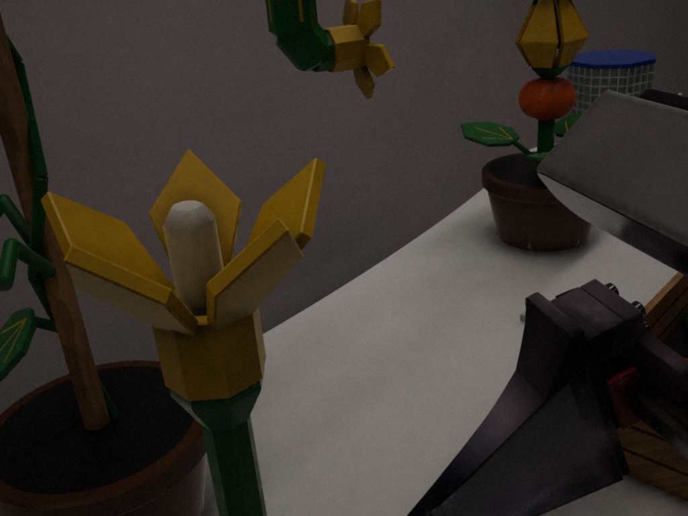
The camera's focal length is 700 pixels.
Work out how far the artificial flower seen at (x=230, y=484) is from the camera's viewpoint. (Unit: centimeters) Looks like 12.3 cm.
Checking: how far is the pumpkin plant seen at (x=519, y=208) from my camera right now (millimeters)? It's roughly 470 mm from the lens.
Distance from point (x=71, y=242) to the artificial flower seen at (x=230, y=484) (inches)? 2.0 in
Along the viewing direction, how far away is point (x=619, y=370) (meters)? Roughly 0.206 m from the viewpoint.
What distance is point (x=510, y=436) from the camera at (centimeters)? Its depth is about 19.8 cm.
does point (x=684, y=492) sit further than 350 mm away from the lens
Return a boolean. false
